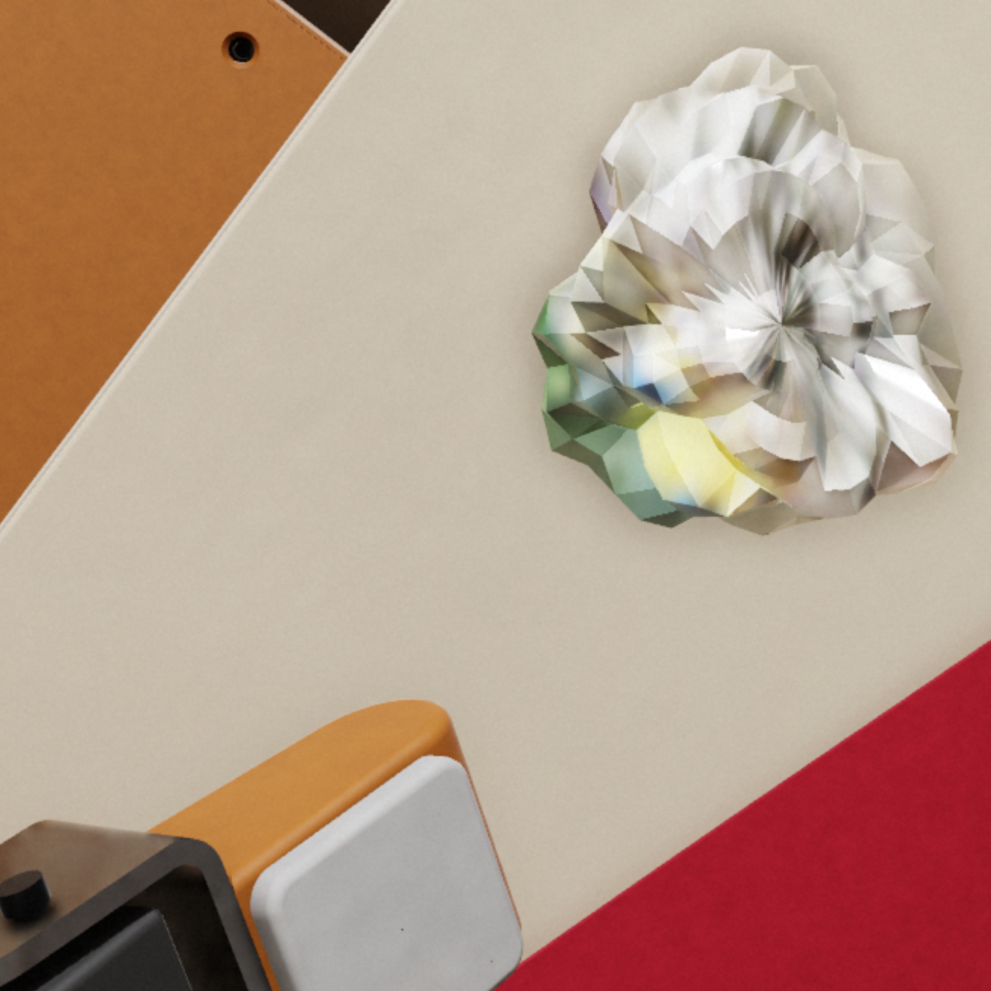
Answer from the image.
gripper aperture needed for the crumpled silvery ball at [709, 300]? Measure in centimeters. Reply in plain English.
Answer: The width across the crumpled silvery ball at [709, 300] works out to 5.1cm.
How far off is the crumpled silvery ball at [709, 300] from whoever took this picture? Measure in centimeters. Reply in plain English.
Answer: From the viewpoint of this photo, the crumpled silvery ball at [709, 300] is 23.3cm away.
